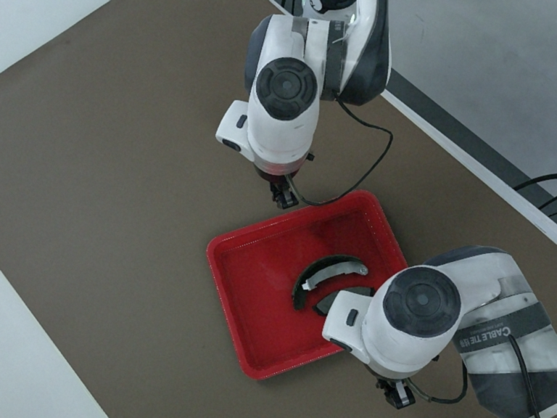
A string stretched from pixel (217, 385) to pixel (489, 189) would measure 62.7 cm.
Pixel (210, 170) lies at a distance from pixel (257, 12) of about 40.4 cm.
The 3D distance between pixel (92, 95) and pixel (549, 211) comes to 152.1 cm.
